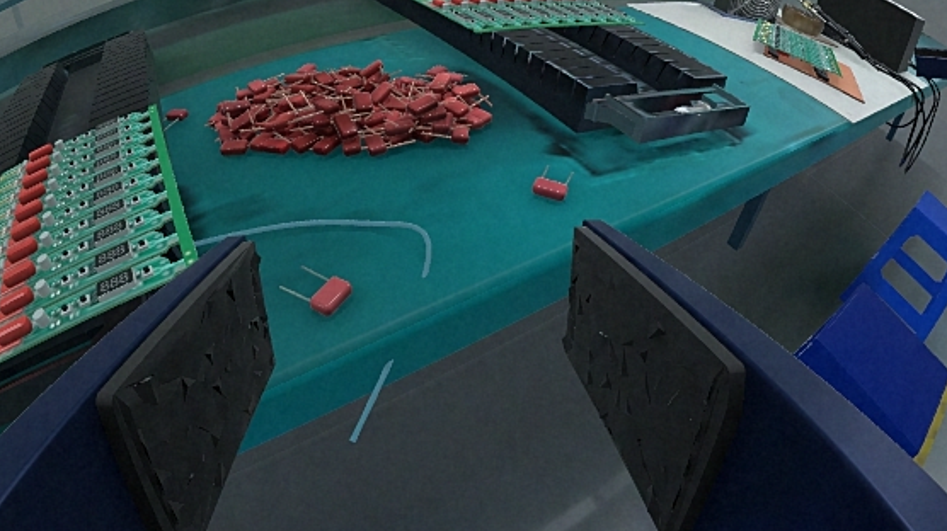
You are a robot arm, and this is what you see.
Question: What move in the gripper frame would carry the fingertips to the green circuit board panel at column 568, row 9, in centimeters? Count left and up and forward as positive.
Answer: [-13.0, +11.8, +34.2]

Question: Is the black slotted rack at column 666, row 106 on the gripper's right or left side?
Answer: right

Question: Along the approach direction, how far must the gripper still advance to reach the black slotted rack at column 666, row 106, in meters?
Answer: 0.224

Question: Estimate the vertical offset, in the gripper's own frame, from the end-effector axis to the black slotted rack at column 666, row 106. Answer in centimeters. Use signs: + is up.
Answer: +4.1

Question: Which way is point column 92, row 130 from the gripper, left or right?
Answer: left

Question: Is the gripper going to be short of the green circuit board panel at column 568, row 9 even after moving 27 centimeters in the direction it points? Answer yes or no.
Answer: Yes

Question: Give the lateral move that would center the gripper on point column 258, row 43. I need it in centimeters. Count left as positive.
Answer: +14.6

